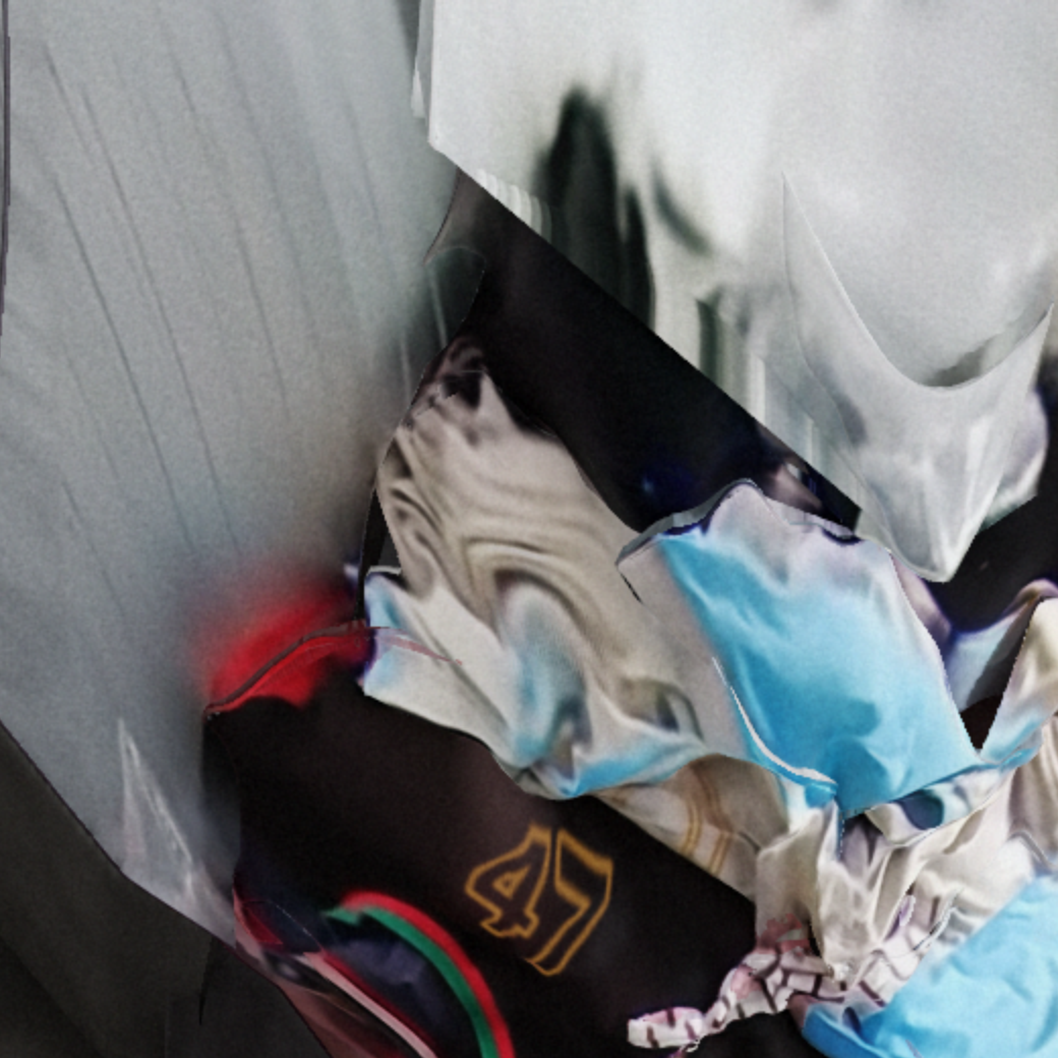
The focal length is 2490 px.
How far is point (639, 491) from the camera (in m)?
1.459
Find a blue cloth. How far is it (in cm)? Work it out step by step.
Pixel: (831, 650)
Edge pixels: (700, 504), (945, 785)
Span in pixels = sqrt((945 - 700)^2 + (785 - 504)^2) = 373 px
Physical span ≈ 21.4 cm
Distance = focal length * physical span / span in pixels = 2490 * 21.4 / 373 = 142.9 cm
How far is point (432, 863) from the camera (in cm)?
146.9
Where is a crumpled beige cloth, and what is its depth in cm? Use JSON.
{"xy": [564, 601], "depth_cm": 150.3}
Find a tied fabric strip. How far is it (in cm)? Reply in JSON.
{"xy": [778, 975], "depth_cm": 143.7}
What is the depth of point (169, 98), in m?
1.594
